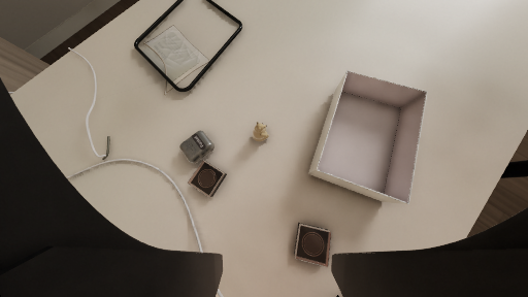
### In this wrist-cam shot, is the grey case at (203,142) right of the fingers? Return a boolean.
false

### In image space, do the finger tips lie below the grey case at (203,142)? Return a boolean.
true

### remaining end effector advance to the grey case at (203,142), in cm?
16.5

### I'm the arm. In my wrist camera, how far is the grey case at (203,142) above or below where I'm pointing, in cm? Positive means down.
-5.8

